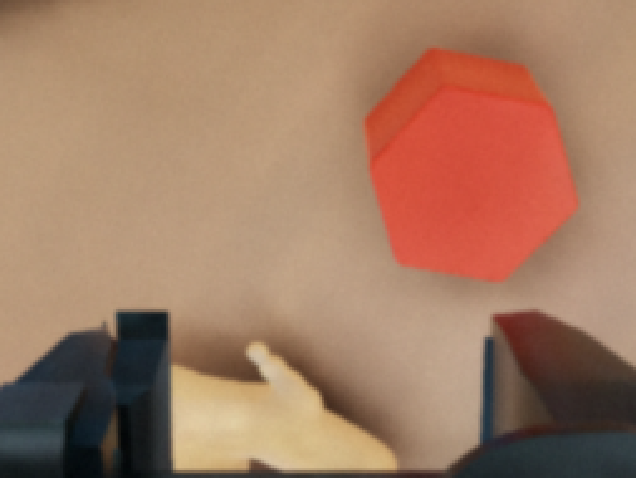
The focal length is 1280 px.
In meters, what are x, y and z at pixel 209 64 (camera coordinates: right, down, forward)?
(-0.019, -0.030, 0.226)

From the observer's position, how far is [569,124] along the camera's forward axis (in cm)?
23.0

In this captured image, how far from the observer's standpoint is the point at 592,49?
225mm

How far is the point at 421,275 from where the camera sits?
240mm

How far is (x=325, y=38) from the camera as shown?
224 millimetres

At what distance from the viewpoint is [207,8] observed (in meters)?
0.223

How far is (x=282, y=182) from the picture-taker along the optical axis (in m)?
0.234

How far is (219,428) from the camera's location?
0.233 meters

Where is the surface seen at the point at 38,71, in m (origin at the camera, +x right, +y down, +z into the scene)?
(-0.049, -0.029, 0.226)

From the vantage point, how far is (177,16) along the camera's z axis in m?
0.223

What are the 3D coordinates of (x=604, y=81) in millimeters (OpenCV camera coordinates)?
(50, -27, 227)

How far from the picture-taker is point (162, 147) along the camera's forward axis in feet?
0.759

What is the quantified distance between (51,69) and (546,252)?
95mm
